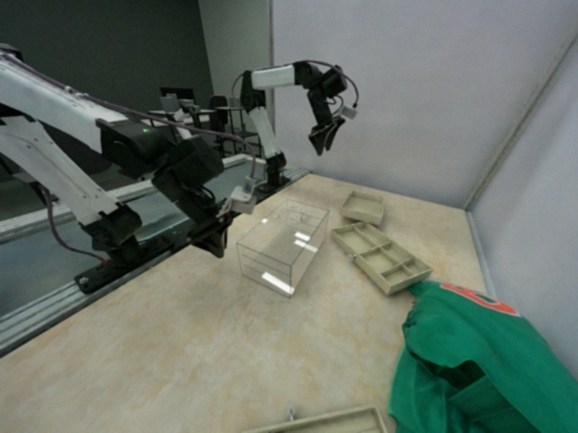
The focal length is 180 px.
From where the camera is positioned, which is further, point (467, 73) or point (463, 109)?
point (463, 109)

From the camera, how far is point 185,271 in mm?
459

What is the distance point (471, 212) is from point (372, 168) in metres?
0.429

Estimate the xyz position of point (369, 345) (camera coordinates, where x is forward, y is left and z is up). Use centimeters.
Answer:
(33.1, -14.4, -23.3)

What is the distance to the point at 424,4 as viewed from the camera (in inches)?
23.83

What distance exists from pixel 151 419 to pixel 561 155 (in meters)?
0.892

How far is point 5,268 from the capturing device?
0.508m

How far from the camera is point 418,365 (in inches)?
11.08

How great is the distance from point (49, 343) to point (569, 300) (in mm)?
852

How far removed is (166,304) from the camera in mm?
387

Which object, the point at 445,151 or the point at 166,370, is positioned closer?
the point at 166,370

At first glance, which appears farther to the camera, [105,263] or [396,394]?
[105,263]

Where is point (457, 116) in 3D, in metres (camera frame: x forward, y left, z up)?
(0.676, -0.622, 0.370)

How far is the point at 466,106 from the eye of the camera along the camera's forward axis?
2.143 feet

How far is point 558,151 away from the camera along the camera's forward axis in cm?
41.1

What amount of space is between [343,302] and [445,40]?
0.902 meters

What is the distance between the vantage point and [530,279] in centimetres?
35.8
